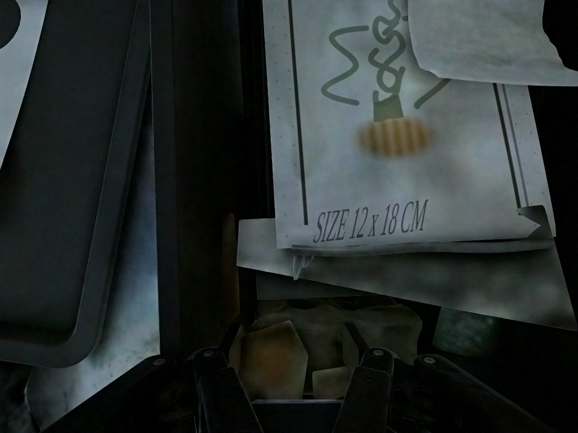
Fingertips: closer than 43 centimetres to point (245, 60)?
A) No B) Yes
B
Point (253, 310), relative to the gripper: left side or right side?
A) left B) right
A
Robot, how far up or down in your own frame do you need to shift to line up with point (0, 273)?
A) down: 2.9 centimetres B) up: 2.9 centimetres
B
